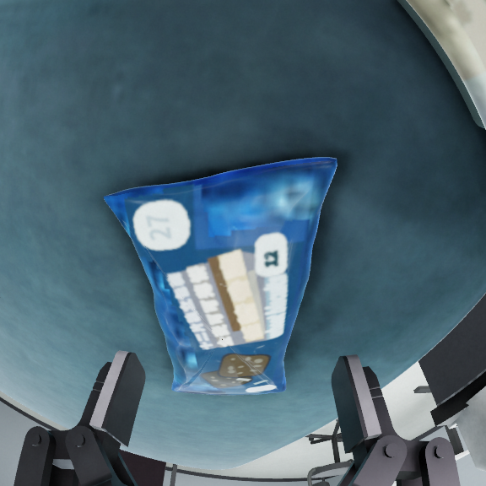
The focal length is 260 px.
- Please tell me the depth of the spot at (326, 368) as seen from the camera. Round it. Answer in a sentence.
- Along the camera's viewing axis, the spot at (326, 368) is 5 inches out.
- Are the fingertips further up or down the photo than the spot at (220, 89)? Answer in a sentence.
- In the photo, the fingertips appear further down.
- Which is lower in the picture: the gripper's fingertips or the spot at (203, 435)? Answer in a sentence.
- In the picture, the spot at (203, 435) appears lower than the gripper's fingertips.
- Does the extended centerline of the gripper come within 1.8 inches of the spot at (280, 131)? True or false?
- false
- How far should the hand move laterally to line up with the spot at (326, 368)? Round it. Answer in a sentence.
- Laterally, the spot at (326, 368) lies away from the gripper tips by 2 inches right.
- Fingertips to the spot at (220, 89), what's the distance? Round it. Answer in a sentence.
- The spot at (220, 89) is located 4 inches from the end effector's fingertips.
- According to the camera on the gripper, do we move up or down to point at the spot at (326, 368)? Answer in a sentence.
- To point straight at the spot at (326, 368), the robot's hand shifts in its camera picture down.
